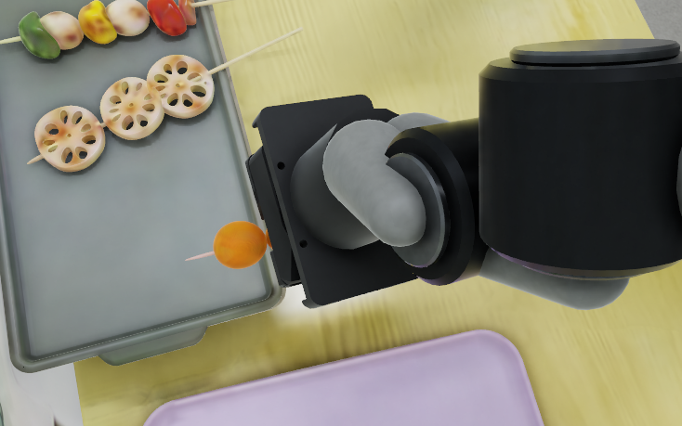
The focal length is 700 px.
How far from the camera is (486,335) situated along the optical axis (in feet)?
1.90

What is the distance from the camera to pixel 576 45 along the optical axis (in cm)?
20.4

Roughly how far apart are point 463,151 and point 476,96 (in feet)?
1.50

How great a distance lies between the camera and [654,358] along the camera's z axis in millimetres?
594

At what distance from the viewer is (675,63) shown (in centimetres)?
17.8

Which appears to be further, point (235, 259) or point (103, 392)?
point (103, 392)

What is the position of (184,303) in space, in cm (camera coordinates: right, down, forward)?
(-11.5, 6.7, 51.7)

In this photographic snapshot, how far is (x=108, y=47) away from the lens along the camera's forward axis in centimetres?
59.0

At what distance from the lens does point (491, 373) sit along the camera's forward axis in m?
0.57

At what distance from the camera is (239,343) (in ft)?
1.89

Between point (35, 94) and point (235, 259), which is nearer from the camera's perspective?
point (235, 259)

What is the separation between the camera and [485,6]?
0.71 meters

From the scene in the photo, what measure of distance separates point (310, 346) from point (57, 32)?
32.8cm

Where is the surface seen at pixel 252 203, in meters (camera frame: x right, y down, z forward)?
(-0.068, -0.007, 0.538)

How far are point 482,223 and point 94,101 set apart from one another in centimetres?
44.1

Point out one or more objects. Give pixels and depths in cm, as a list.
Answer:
- mixed vegetable skewer (58,33): 56.8 cm
- orange ball skewer (229,249): 41.3 cm

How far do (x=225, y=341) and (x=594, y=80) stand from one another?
0.45 metres

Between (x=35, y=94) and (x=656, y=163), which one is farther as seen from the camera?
(x=35, y=94)
